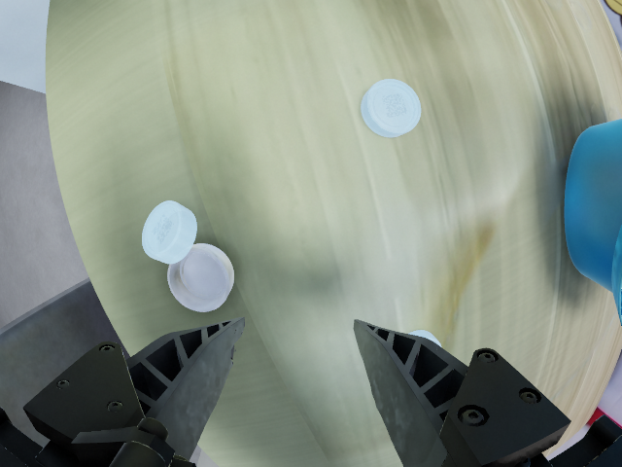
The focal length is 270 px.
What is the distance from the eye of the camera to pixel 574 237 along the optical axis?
154mm

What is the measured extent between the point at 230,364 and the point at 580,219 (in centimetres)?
25.9

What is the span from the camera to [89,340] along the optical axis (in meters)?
0.17

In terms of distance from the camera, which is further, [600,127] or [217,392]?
[600,127]

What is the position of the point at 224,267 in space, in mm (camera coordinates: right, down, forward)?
(-45, 17, 137)

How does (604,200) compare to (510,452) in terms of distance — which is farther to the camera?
(604,200)

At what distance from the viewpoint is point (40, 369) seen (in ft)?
0.34

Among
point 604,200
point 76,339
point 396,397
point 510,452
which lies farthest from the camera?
point 76,339

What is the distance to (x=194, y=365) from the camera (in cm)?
6.2

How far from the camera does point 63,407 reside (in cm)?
2.8

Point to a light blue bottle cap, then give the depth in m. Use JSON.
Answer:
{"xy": [160, 229], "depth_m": 0.127}

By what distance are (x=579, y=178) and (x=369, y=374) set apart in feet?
0.73

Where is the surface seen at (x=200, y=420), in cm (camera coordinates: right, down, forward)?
(-3.1, 5.3, 6.1)

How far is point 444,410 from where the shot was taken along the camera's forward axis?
4.5 centimetres

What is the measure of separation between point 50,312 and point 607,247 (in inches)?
16.61

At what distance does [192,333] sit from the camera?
0.272ft

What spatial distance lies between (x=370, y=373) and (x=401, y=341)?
0.01m

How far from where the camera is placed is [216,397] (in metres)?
0.07
